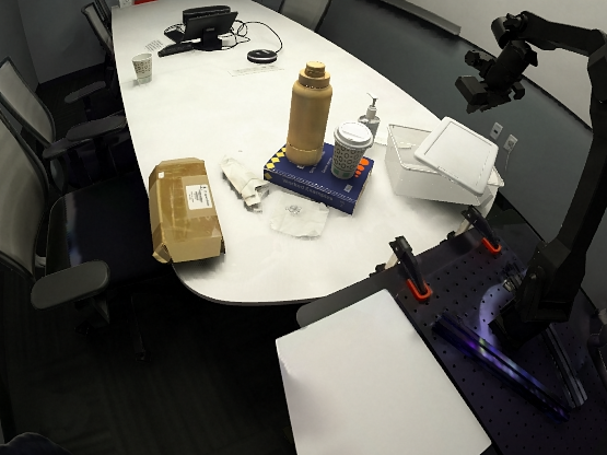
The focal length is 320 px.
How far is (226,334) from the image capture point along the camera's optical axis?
1.270m

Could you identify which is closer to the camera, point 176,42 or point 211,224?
point 211,224

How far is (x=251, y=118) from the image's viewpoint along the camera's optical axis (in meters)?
0.993

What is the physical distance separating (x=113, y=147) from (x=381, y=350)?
141.1 cm

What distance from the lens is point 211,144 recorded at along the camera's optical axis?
2.902 ft

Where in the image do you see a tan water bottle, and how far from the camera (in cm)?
(314, 119), 68.8 cm

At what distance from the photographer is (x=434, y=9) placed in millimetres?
1857

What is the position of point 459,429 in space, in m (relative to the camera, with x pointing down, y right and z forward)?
(0.268, 0.211, 0.337)

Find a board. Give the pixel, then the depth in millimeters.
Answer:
(365,359), 395 millimeters

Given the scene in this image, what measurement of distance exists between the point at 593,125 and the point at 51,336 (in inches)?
72.33

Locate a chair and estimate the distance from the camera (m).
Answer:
(8, 173), 0.698 m

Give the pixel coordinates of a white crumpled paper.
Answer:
[310, 219]

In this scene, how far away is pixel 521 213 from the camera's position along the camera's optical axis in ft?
6.156

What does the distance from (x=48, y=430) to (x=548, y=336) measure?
1.662 metres

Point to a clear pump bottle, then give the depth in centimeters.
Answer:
(373, 123), 87.6 centimeters

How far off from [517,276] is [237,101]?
3.263ft

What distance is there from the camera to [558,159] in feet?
4.948

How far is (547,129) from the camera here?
59.63 inches

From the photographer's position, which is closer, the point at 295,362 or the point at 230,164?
the point at 295,362

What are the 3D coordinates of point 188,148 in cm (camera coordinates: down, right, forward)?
(-22.9, -32.8, 86.6)

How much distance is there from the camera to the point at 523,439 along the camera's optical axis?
1.043ft

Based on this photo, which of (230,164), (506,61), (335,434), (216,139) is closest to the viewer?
(335,434)

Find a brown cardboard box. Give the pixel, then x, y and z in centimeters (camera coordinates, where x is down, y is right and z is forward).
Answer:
[174, 214], at (-2.7, -26.6, 62.8)
